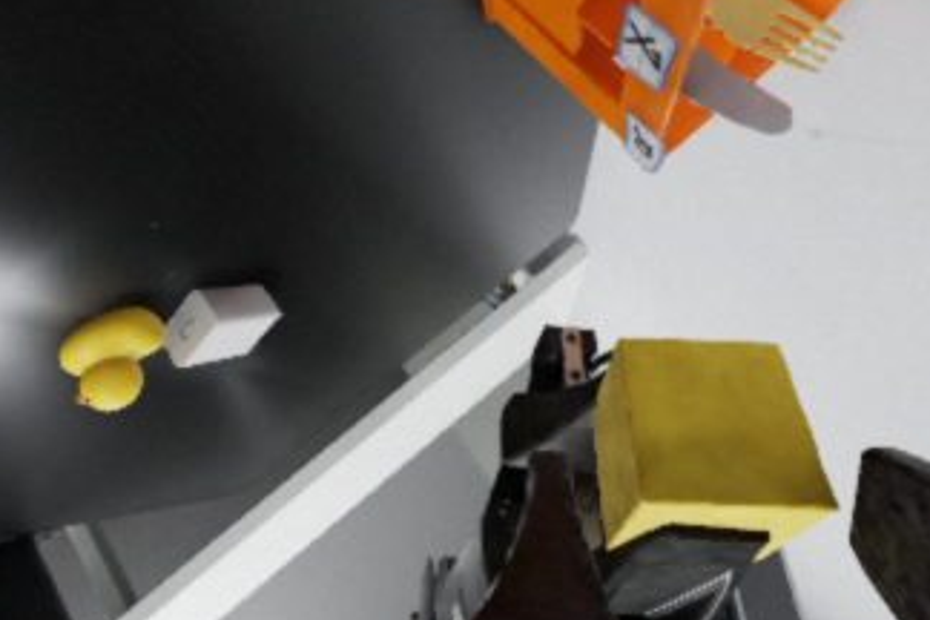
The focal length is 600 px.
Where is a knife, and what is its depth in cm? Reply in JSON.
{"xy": [747, 113], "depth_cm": 22.5}
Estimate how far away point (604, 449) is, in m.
0.137
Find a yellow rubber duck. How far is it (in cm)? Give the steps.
Pixel: (93, 343)
Edge pixels: (98, 316), (135, 395)
Span in the image = sqrt((135 - 98)^2 + (395 - 316)^2) = 87 px
Physical span ≈ 4.6 cm
Distance from the camera = focal length * physical span / span in the image = 600 * 4.6 / 87 = 31.7 cm
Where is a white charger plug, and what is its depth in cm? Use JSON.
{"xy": [236, 331], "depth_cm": 36.9}
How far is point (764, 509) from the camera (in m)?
0.106
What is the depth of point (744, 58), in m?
0.309
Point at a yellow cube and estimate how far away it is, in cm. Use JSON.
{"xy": [707, 452], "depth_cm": 11.1}
